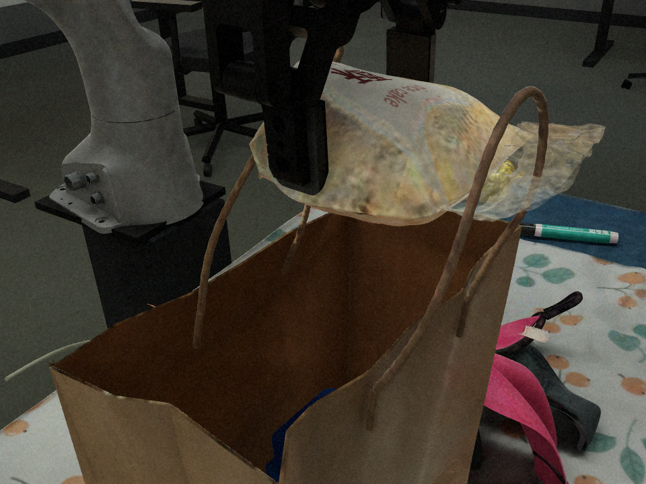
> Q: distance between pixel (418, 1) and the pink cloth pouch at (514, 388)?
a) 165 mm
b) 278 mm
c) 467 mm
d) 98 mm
b
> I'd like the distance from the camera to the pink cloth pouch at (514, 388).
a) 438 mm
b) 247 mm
a
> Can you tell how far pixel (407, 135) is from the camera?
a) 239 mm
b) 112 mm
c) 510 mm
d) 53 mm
a
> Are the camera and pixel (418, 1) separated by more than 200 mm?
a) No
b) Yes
b
